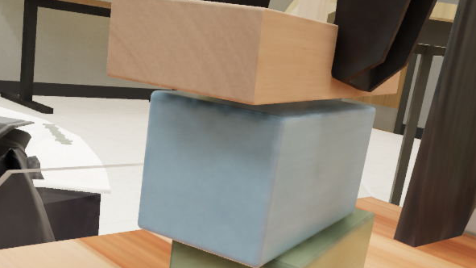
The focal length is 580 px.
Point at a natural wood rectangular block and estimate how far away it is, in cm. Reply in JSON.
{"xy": [220, 32], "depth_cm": 9.0}
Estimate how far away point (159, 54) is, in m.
0.10
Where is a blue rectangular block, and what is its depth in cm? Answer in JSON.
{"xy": [204, 193], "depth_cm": 11.2}
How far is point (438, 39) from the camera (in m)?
1.08
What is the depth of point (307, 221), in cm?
12.7
